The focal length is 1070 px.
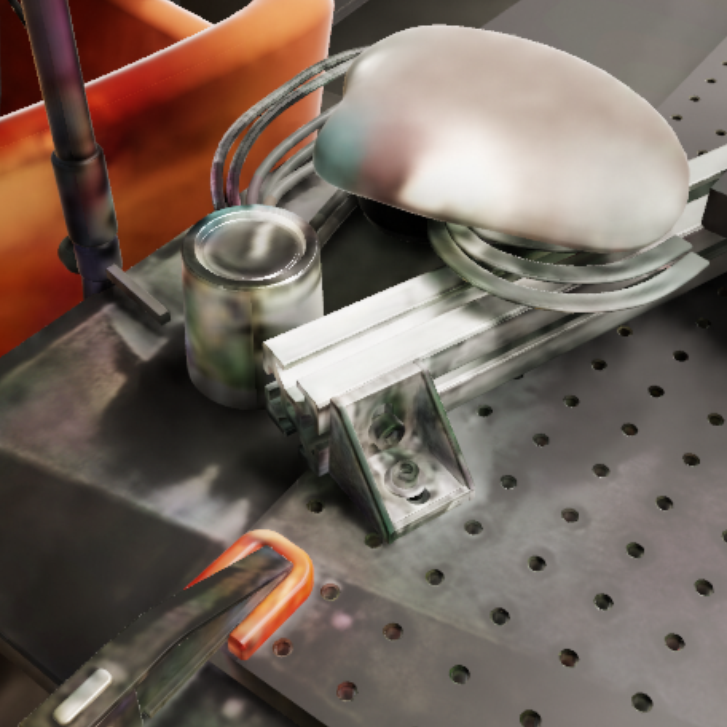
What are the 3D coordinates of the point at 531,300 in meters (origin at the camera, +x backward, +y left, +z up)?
(-0.392, -0.062, 0.023)

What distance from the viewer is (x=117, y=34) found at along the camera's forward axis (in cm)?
101.0

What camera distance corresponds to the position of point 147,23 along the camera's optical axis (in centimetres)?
96.6

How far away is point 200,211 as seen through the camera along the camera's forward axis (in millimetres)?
748

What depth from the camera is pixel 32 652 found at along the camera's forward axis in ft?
1.19

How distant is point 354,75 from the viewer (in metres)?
0.46

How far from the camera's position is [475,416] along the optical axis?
1.393 ft

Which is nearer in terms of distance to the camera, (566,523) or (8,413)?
(566,523)

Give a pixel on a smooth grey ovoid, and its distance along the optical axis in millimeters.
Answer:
(428,157), 410 millimeters

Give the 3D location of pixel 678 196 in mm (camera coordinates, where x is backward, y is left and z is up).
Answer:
(-411, -122, 64)

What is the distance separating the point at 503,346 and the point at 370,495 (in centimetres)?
9.6

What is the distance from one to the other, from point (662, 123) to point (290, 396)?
19.2 cm

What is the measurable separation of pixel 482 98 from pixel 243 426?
16.4 centimetres

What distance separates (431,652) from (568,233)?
15.9cm

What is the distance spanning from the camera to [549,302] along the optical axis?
391 mm

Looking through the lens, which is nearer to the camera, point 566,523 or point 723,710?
point 723,710

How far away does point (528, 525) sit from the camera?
1.275 feet

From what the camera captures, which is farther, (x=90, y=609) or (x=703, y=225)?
(x=703, y=225)
